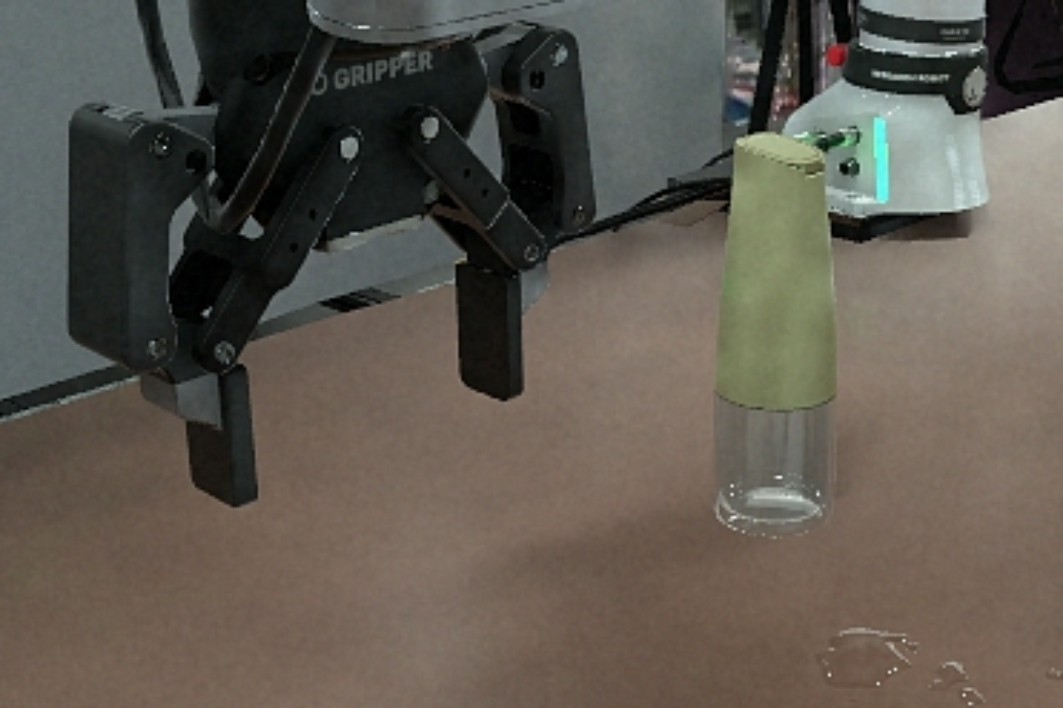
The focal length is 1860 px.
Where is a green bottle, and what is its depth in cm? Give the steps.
Location: (775, 408)
Edges: (775, 132), (775, 535)
Apparent size = 535 - 132 = 403 px
True size ≈ 23.5 cm
Depth = focal length × true size / apparent size = 1860 × 23.5 / 403 = 108.5 cm
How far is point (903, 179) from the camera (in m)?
1.656
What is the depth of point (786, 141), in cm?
106.4
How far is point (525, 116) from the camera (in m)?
0.527
